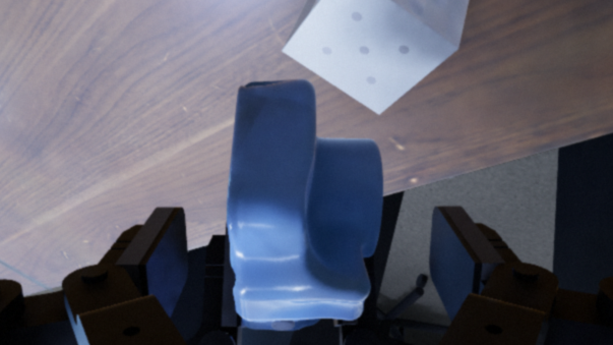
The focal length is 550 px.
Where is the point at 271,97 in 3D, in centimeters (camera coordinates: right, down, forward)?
(-0.9, -2.0, 14.8)

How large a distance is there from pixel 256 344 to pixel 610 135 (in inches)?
20.98

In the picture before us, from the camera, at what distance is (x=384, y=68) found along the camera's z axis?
0.743ft

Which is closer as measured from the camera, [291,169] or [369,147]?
[291,169]

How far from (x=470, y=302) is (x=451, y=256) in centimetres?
4.5

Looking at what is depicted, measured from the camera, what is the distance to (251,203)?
5.10 inches

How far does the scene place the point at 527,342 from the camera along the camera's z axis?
7.9 cm

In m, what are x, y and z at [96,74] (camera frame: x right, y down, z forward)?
(-0.146, -0.068, 0.381)

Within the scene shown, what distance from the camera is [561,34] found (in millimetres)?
249

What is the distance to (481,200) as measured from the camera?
70.08 inches

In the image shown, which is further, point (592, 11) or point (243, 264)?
point (592, 11)

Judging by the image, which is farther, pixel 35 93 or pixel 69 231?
pixel 69 231

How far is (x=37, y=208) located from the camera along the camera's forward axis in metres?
0.611

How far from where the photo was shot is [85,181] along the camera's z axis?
20.46 inches

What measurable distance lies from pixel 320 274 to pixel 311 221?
1.8 centimetres

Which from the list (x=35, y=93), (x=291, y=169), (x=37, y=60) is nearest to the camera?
(x=291, y=169)

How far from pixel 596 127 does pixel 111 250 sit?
254 mm

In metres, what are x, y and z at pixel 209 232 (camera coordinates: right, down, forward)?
(-0.093, 0.058, 0.526)

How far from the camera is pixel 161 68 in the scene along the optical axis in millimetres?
354

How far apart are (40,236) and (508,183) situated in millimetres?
1373

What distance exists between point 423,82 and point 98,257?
0.524 m

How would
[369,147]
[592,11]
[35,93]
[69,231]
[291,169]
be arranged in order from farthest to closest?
[69,231] → [35,93] → [592,11] → [369,147] → [291,169]

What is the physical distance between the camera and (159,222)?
13.7cm
